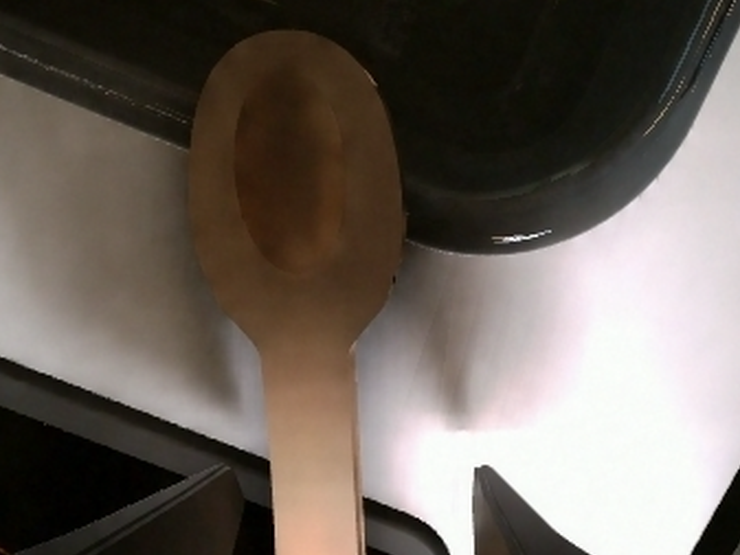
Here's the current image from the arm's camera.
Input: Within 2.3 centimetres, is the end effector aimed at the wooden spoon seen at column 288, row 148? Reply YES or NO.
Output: NO
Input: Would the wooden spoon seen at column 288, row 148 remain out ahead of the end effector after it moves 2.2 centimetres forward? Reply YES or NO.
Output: YES
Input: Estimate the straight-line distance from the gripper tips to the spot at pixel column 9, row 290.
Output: approx. 7.9 centimetres
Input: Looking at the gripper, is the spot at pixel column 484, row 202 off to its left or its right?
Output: right
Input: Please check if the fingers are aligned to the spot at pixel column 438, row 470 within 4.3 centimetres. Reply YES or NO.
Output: YES
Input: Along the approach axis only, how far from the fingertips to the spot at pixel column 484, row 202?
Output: approx. 3.3 centimetres
